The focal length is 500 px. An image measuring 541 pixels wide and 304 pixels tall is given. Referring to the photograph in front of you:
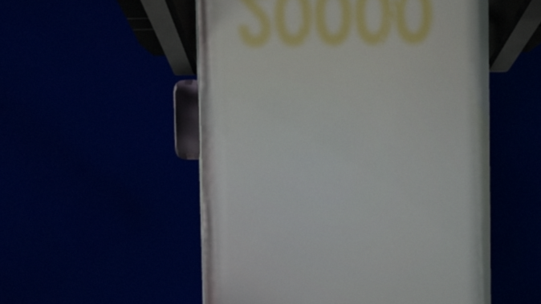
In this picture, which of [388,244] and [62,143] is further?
[62,143]

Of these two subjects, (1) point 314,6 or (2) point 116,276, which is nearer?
(1) point 314,6

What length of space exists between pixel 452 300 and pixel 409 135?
41mm

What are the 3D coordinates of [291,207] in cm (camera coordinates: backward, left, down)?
(-12.1, -0.5, 1.3)

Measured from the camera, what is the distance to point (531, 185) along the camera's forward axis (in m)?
0.264

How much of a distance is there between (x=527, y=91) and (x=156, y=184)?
20.8 cm

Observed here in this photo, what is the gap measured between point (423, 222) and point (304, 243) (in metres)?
0.029

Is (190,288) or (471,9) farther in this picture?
(190,288)

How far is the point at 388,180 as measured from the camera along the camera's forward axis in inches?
4.68

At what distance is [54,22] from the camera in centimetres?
28.5

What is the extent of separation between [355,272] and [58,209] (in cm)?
21.4

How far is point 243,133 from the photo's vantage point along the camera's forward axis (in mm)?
122

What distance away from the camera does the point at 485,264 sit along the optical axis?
0.118m

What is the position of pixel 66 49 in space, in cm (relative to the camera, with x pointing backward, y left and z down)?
(-28.5, 11.0, -5.5)

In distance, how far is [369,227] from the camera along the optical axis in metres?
0.119

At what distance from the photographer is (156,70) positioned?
0.921 feet

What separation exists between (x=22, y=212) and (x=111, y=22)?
0.115m

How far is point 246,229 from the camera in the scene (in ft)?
0.398

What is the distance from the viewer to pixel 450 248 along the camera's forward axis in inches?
4.63

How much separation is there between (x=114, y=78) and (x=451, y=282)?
0.220 metres

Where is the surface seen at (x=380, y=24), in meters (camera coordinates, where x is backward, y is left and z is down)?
(-0.120, -0.026, -0.030)
